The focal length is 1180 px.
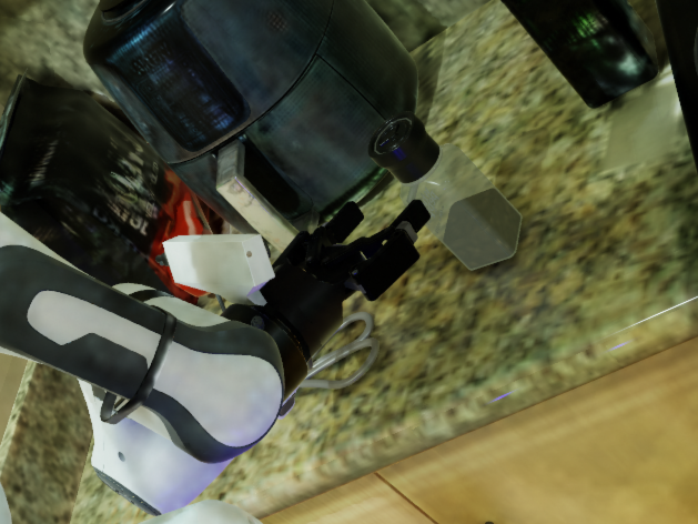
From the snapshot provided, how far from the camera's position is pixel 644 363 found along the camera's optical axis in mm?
1050

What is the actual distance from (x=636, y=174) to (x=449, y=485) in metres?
0.354

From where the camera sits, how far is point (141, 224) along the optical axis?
1456 mm

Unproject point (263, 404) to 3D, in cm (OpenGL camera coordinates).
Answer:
(-5.9, -9.8, -80.7)

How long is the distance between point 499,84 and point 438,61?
144 millimetres

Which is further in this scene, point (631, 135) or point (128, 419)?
point (631, 135)

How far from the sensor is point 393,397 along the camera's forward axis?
43.68 inches

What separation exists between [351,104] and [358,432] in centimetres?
37.5

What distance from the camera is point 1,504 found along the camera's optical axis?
577 mm

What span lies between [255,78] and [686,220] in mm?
469

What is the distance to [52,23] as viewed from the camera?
151.2 cm

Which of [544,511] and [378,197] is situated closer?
[544,511]

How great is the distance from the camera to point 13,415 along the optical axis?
136.6 cm

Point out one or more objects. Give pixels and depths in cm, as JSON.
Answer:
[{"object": "black air fryer", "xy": [194, 21], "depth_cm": 121.1}]

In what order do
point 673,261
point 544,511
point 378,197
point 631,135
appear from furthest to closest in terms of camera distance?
point 378,197 > point 544,511 > point 631,135 > point 673,261

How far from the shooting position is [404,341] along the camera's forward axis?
1.152 metres

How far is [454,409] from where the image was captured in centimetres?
105.7

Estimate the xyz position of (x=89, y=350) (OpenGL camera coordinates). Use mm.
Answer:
(-161, -55, -723)
